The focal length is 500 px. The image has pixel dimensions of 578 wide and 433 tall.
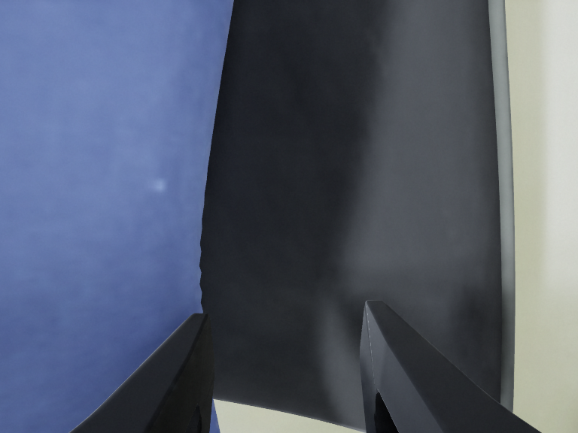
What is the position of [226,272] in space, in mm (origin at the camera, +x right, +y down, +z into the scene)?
(-16, 14, 127)

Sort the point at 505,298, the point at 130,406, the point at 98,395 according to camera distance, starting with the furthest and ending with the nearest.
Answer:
1. the point at 505,298
2. the point at 98,395
3. the point at 130,406

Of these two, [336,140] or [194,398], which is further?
[336,140]

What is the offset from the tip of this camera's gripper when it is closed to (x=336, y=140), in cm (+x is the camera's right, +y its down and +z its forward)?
(1.1, -3.7, 2.1)

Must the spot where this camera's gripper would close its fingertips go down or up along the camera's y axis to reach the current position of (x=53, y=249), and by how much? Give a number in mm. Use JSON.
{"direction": "up", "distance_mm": 16}

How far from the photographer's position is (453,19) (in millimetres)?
102

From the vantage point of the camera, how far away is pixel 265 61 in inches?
4.04

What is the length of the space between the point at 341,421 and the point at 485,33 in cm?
11.8

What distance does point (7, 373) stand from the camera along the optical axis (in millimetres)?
64

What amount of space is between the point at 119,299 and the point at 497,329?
0.335 feet

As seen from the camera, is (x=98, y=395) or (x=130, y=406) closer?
(x=130, y=406)

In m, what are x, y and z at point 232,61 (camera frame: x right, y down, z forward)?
(-0.012, -0.032, 0.103)

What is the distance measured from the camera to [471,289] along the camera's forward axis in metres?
0.124

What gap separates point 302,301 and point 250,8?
7.1 centimetres

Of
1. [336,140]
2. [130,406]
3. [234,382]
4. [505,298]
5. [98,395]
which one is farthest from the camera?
[234,382]

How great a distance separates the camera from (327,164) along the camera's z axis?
11.0cm

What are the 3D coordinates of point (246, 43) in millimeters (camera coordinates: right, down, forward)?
(-9, -36, 102)

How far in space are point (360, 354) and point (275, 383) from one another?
6.9 centimetres

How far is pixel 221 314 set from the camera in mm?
135

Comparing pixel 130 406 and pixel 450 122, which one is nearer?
pixel 130 406

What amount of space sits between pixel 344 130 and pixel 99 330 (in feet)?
0.209

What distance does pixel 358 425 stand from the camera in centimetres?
15.4

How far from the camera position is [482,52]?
108mm

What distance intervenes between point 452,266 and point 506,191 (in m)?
0.023

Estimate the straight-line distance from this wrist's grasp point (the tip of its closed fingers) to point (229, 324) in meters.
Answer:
0.052

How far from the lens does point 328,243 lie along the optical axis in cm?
11.9

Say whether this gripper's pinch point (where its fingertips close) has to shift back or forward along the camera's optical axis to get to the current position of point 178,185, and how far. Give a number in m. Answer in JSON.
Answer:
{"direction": "back", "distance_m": 0.017}
